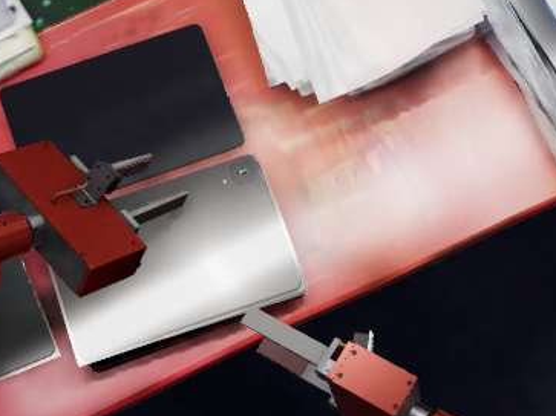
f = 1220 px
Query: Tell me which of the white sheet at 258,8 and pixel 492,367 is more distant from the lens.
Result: pixel 492,367
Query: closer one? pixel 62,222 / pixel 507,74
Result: pixel 62,222
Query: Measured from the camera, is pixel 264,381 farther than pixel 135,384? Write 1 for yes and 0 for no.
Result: 1
